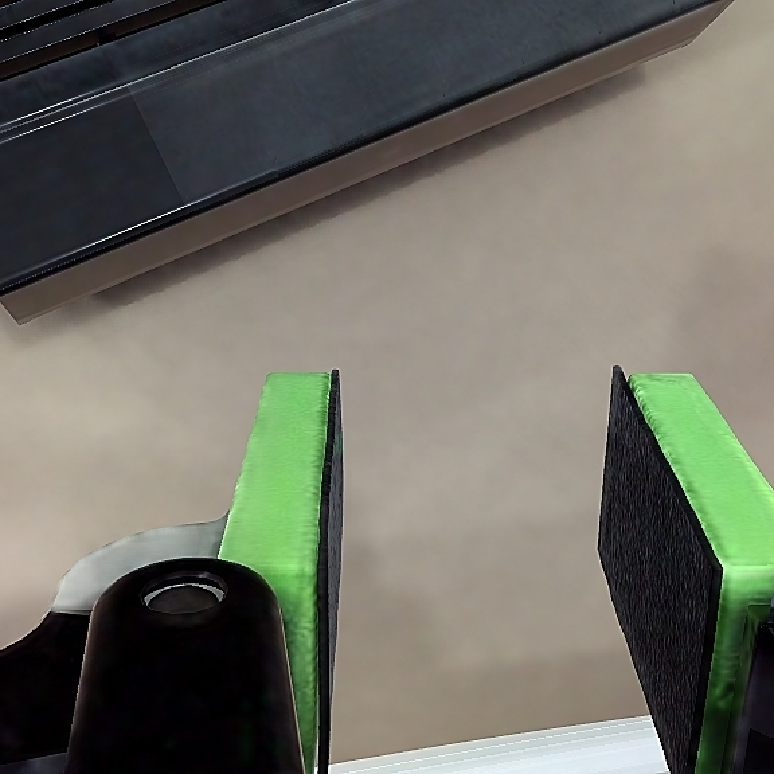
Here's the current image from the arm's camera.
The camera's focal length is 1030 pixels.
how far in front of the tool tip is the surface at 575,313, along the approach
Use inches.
6.1 inches
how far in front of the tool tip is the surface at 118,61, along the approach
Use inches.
5.5 inches
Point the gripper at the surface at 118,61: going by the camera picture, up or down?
up
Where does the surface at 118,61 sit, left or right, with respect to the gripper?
left
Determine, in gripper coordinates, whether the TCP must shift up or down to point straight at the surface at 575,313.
down
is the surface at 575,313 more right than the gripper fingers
yep
